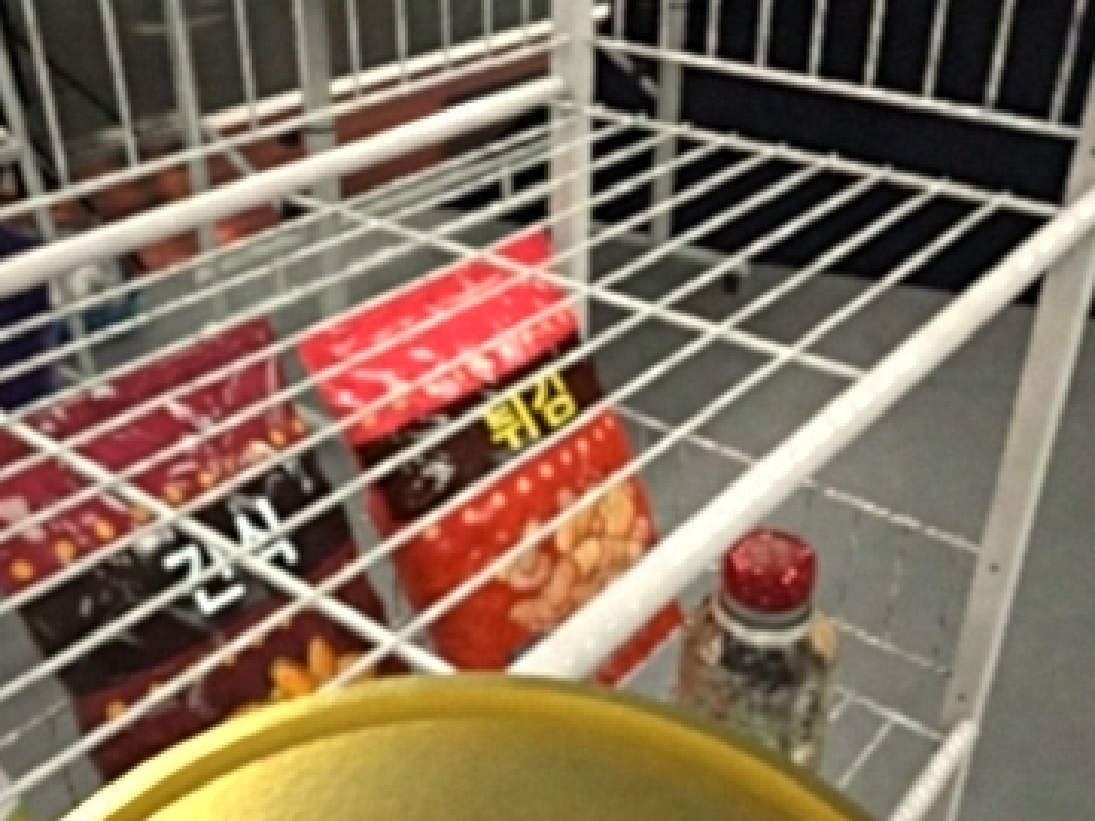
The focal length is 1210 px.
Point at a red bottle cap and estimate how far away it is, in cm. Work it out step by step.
Position in the image: (771, 554)
Opposite edges: (723, 564), (815, 577)
Size in the image = sqrt((815 - 723)**2 + (577 - 564)**2) = 93 px
True size ~ 3.6 cm
Distance = focal length * true size / size in the image = 1210 * 3.6 / 93 = 46.8 cm
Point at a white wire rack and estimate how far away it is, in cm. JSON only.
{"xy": [1056, 339], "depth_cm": 47.5}
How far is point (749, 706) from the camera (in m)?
0.493
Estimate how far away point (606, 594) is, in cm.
24.0
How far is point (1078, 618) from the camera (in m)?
1.568
